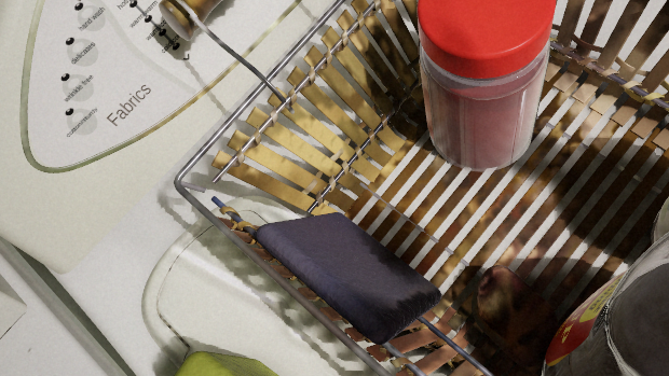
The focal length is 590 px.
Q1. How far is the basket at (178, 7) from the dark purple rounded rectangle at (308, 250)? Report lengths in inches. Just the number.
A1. 6.2

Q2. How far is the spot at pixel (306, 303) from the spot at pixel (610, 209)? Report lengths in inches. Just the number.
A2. 7.9

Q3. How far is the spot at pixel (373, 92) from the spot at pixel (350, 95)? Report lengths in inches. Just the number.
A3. 0.8

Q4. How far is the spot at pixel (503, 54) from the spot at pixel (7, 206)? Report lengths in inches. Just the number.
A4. 12.5

